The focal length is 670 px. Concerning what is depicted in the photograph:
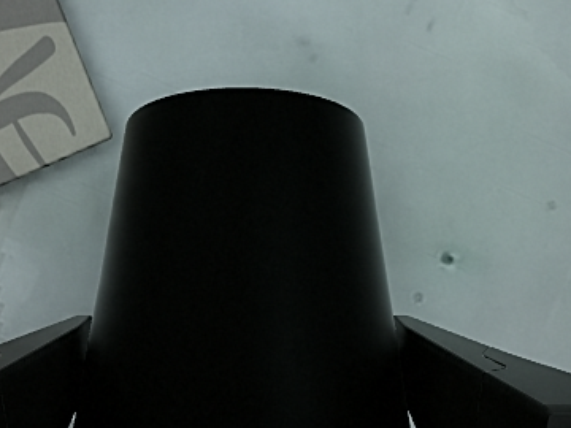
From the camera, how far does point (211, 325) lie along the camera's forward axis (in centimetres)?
13.1

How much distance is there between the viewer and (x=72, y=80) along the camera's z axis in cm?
20.3

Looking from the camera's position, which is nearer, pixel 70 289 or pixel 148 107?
pixel 148 107

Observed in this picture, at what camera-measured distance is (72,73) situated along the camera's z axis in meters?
0.203

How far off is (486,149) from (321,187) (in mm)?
91

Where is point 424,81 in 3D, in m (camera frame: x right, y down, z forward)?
(0.044, -0.042, 0.214)

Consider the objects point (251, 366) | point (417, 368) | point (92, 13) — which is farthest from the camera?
point (92, 13)

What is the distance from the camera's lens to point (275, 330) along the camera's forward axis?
0.132 metres

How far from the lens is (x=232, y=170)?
14.1cm

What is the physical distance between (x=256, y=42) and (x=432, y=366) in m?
0.116

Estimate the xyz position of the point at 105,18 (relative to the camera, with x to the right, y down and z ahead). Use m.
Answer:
(-0.057, -0.062, 0.207)

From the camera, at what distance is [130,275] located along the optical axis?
14.2 centimetres

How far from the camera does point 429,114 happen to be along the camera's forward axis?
0.215 metres

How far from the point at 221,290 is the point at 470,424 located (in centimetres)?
5.4

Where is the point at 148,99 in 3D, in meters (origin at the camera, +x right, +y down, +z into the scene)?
(-0.044, -0.037, 0.210)

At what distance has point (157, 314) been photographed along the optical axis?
0.135 m

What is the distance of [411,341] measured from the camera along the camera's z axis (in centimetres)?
15.7

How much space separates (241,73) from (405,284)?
85mm

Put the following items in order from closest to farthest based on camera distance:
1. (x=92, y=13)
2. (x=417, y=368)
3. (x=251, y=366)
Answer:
(x=251, y=366), (x=417, y=368), (x=92, y=13)

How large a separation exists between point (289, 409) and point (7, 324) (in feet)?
0.405

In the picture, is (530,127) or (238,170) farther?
(530,127)

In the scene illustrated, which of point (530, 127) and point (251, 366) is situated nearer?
point (251, 366)

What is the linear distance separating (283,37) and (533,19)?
0.079 metres
